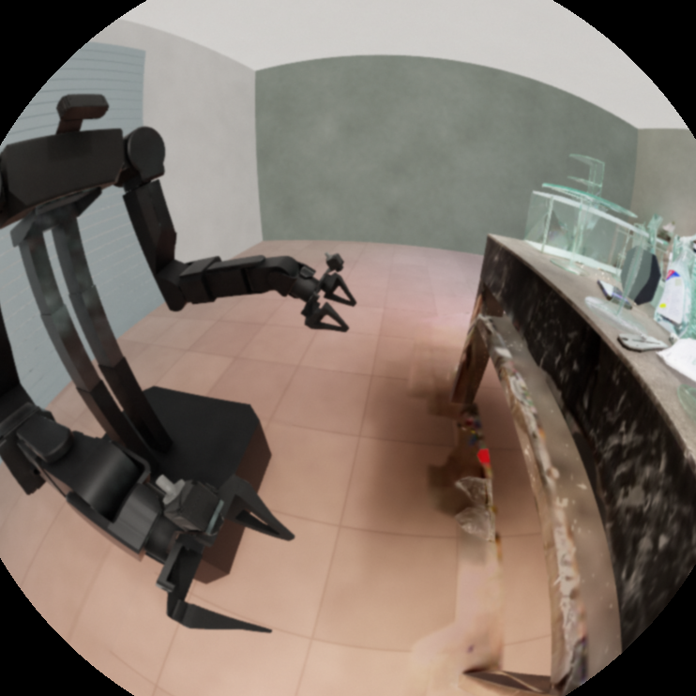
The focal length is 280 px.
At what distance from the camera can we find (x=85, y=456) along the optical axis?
0.15 m

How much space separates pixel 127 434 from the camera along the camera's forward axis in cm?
56.0

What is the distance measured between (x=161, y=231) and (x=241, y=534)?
883 mm

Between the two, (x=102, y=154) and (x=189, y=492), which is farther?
(x=102, y=154)

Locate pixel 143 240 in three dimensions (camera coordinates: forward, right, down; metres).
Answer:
(0.500, -0.477, -0.253)

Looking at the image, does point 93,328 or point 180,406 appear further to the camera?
point 180,406

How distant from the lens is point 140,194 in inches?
16.74

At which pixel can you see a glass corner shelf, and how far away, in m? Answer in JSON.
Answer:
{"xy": [597, 181], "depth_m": 0.560}

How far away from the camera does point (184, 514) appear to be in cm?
11.4

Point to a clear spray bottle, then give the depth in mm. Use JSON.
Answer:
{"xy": [662, 309], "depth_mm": 334}

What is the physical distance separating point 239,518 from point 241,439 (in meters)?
0.61

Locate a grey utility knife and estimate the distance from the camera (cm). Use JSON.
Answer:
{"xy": [638, 341], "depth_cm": 26.5}

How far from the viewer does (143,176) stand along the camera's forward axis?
0.40m

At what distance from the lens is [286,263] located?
0.56 meters

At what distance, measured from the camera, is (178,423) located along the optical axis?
829 mm

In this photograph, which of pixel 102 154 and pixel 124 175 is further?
pixel 124 175

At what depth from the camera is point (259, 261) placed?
55.5cm

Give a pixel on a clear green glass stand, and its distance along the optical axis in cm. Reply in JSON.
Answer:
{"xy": [640, 256], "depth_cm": 26.6}

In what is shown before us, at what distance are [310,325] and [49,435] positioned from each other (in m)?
0.49

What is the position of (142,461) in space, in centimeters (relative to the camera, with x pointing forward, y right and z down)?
(17.7, -17.3, 9.5)

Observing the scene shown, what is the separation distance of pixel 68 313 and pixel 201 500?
1.925 feet
